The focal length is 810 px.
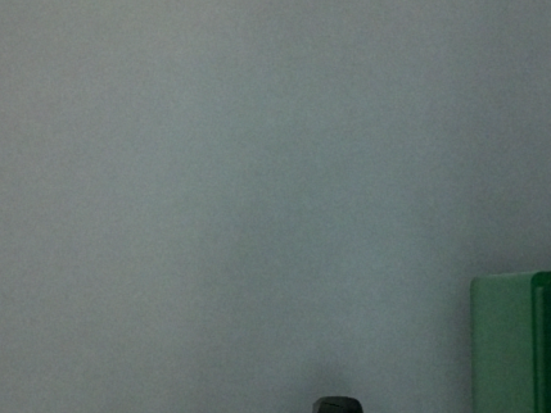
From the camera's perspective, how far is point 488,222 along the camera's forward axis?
5.56 inches

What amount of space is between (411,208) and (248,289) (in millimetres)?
32

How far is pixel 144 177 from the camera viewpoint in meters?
0.147

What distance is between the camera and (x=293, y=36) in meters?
0.148

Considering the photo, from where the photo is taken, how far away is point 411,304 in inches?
5.55

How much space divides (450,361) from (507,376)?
34 mm

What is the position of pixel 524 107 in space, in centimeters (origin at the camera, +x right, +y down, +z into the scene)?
(4.4, -1.8, 14.3)

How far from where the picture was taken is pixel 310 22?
0.484ft

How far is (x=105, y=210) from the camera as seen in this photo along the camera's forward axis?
0.484ft

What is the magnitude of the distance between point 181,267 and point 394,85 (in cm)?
5.0

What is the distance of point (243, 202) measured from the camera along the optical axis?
14.5cm

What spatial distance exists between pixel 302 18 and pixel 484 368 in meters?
0.069

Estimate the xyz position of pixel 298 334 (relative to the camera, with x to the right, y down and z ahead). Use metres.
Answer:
(0.004, 0.022, 0.142)

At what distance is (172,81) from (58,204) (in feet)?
0.100

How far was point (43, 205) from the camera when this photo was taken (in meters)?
0.148

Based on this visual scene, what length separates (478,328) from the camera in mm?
130

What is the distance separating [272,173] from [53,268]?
0.141ft

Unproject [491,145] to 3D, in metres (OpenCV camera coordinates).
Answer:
(0.038, -0.011, 0.143)
